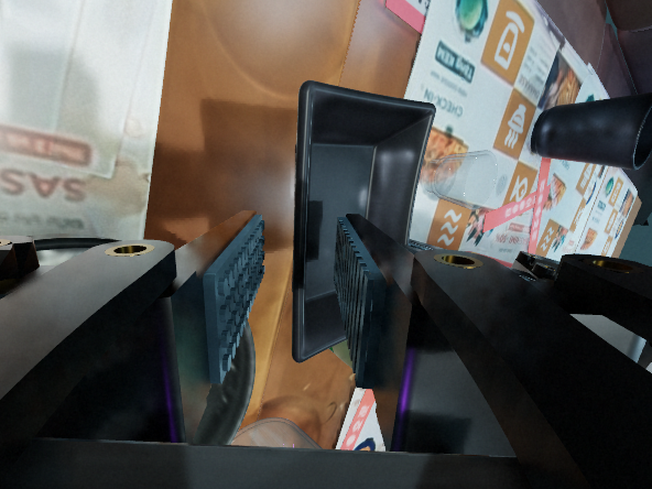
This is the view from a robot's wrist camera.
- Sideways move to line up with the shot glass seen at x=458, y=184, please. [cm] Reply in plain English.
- 13.9 centimetres to the right, more or less.
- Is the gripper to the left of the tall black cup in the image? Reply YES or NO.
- YES.
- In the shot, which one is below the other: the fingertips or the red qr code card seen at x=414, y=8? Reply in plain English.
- In the shot, the fingertips are below the red qr code card seen at x=414, y=8.
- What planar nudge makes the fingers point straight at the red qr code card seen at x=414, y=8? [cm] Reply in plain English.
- Needs 8.8 centimetres to the right and 14.3 centimetres up to point at the red qr code card.
